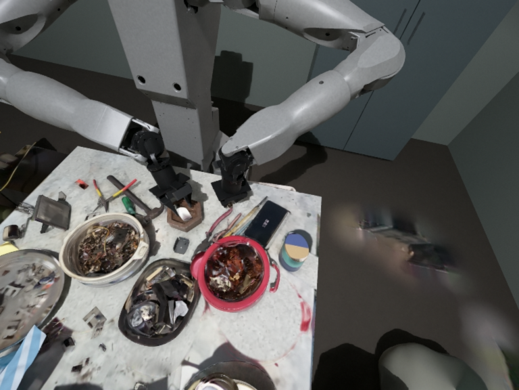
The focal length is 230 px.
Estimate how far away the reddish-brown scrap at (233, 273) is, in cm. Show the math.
Actual size ≈ 13.8 cm
Edge pixels: (214, 253), (251, 291)
Size in pixels = sqrt((251 - 214)^2 + (291 - 253)^2) = 53 px
Depth = focal length * actual size / size in pixels = 230 * 13.8 / 53 = 59.9 cm
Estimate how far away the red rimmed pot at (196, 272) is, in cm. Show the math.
Actual size ≈ 18.4 cm
Edge pixels: (200, 291), (267, 257)
Size in pixels = sqrt((267 - 200)^2 + (291 - 257)^2) = 75 px
Depth = focal length * actual size / size in pixels = 230 * 18.4 / 75 = 56.4 cm
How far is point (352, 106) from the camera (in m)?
1.767
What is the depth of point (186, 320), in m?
0.552
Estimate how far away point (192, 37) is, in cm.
70.9
